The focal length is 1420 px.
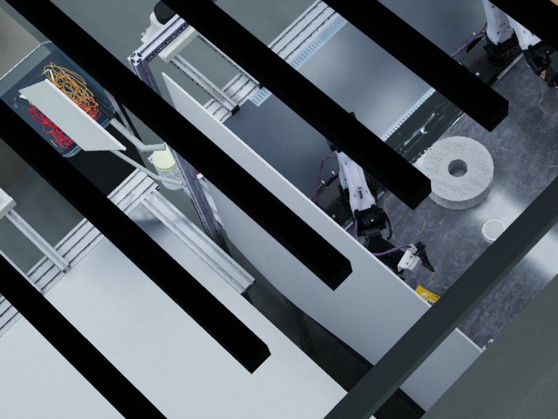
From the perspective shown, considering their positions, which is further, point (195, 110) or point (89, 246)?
point (89, 246)

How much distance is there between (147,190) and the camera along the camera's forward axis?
4.191m

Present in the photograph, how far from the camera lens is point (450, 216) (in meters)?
4.023

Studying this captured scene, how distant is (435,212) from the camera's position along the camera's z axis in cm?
403.3

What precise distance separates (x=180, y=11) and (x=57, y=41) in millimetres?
181

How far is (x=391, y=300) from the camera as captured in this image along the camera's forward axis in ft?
10.421

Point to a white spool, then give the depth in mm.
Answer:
[466,162], 4010 mm

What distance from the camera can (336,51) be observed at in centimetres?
427.8

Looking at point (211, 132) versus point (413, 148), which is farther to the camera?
point (413, 148)

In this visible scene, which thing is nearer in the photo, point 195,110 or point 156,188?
point 195,110

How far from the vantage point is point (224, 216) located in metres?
3.947

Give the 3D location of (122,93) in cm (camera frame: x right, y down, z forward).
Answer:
(-21.7, -16.1, 196.7)

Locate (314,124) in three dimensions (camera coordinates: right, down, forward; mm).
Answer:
(48, -117, 1937)

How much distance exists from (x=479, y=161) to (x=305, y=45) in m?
0.674

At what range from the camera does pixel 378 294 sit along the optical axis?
10.608 ft

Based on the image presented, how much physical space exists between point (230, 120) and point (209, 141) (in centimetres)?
232.0

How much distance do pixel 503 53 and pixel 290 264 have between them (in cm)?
90.8

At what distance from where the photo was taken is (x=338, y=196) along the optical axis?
4.062 metres
